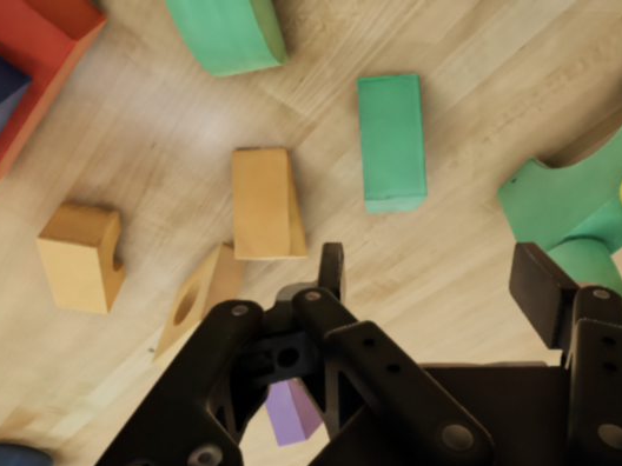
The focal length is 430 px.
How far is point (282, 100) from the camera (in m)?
0.262
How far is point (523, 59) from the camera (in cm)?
24.9
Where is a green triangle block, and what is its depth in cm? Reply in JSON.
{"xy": [397, 142], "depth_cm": 24.9}
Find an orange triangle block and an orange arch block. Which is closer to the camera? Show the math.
Orange triangle block: pixel (269, 204), depth ~ 28.0 cm
Orange arch block: pixel (91, 285), depth ~ 31.1 cm
Depths: 28.0 < 31.1
Closer: orange triangle block
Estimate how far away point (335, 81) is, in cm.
25.5
